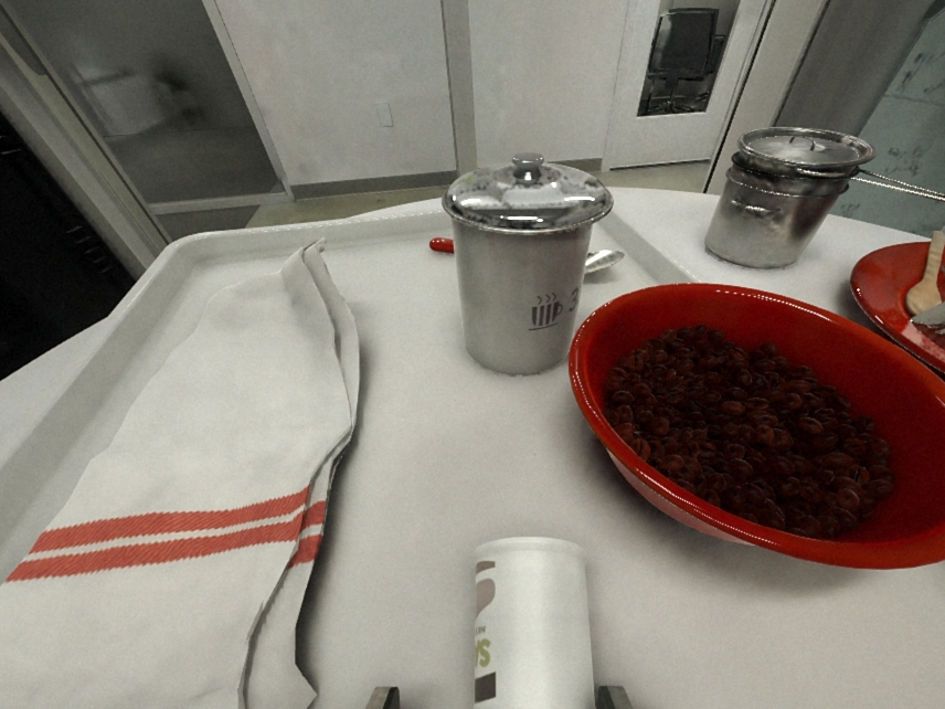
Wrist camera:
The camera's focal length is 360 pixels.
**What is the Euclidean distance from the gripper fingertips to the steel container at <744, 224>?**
Roughly 39.6 centimeters.

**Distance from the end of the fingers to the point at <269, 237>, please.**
Roughly 42.6 centimeters.

